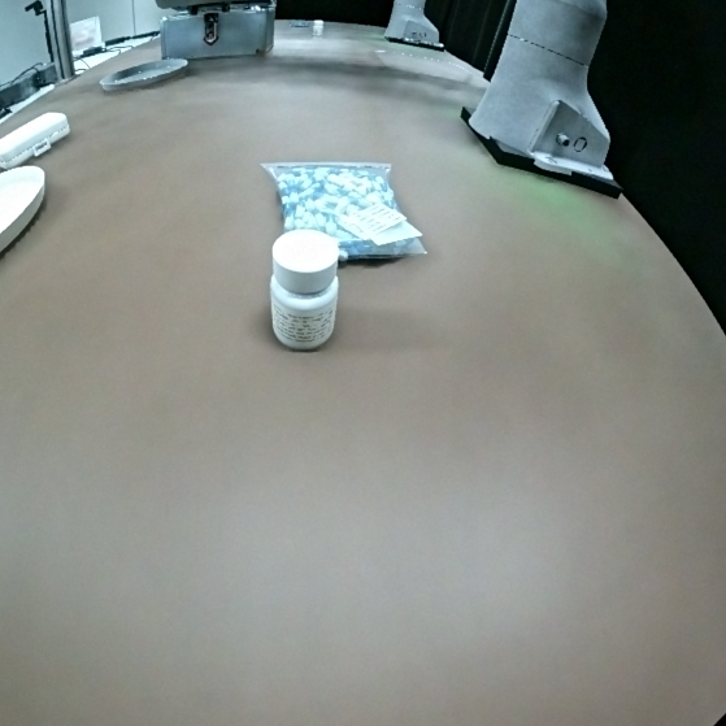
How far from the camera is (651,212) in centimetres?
38.6

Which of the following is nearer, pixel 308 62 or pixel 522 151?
pixel 522 151

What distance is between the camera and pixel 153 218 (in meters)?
0.246

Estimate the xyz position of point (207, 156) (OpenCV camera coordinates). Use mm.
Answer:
(-155, -204, 310)

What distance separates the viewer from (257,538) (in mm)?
141

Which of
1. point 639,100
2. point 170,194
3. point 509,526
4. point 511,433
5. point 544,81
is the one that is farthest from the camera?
point 639,100

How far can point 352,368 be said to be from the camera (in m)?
0.196

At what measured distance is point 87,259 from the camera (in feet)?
0.702

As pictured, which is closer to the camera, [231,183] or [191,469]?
[191,469]

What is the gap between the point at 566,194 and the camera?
37.8 cm

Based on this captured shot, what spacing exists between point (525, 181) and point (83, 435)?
0.469 metres

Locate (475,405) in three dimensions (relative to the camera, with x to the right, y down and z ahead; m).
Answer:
(0.060, 0.023, 0.193)

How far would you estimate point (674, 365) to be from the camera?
240 millimetres

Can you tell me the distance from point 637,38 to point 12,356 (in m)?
0.844

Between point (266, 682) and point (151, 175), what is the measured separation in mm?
385

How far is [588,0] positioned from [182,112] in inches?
20.77

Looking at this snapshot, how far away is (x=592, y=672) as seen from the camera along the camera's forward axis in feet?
0.376
